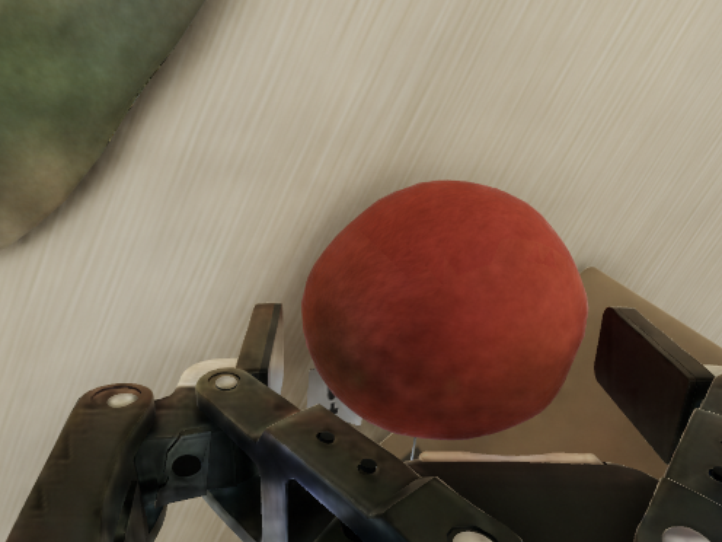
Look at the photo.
**Question:** How far does the camera sit from the spot at <674, 209>? Answer in centimeters. Leave out the unit.
**Answer:** 23.5

**Question:** Range to the spot at <482, 76>? Answer in centimeters. Leave out the unit.
**Answer:** 18.2

**Question:** I want the one farther from the camera, the spot at <628, 152> or the spot at <395, 351>.
**Answer:** spot at <628, 152>

**Question:** What is the Euclidean distance between the spot at <516, 306> and the spot at <676, 287>? Answer in centimeters. Leave out the unit.
**Answer:** 15.3

**Question:** I'm checking: the spot at <516, 306> further than 30 cm from the camera?
**Answer:** no

**Question:** depth from camera for the spot at <676, 287>
Answer in centimeters. Leave out the unit.
**Answer:** 25.6

**Question:** What depth does the camera see the spot at <601, 264> at? Answer in centimeters. Leave out the unit.
**Answer:** 23.5

